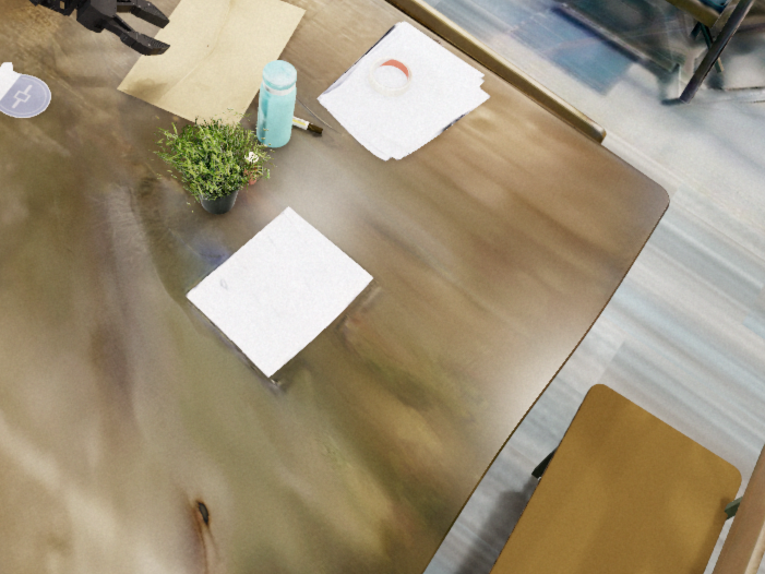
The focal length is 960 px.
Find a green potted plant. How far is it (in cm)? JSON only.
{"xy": [213, 167], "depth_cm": 172.1}
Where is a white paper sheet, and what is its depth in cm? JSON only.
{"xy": [288, 294], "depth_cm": 180.4}
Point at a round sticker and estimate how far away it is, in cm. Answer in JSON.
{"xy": [18, 87], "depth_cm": 192.8}
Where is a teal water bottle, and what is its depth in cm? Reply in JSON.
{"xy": [273, 109], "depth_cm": 185.0}
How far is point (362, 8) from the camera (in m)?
2.19
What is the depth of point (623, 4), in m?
3.39
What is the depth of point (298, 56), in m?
2.09
